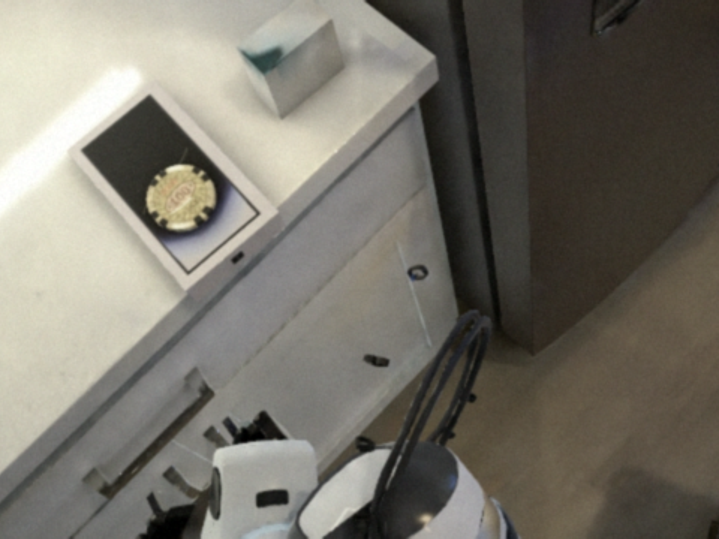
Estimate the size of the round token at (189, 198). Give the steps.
True size ~ 5.8 cm
Opposite edges: (146, 198), (215, 198)
Size in pixels = 215 - 146 = 69 px
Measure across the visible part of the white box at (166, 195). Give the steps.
True size ~ 9.8 cm
Opposite edges: (130, 227), (221, 150)
Size in pixels = sqrt((221 - 130)**2 + (227 - 150)**2) = 119 px
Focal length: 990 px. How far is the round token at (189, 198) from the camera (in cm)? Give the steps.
Depth = focal length * true size / size in pixels = 990 * 5.8 / 69 = 83.2 cm
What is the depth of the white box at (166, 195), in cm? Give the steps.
Depth = focal length * true size / size in pixels = 990 * 9.8 / 119 = 81.5 cm
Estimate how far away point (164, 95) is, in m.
0.849
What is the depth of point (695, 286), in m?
1.696
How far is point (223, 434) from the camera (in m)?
1.133
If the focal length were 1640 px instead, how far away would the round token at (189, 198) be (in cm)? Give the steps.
Depth = focal length * true size / size in pixels = 1640 * 5.8 / 69 = 137.9 cm
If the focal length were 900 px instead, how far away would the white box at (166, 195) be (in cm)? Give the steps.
Depth = focal length * true size / size in pixels = 900 * 9.8 / 119 = 74.1 cm
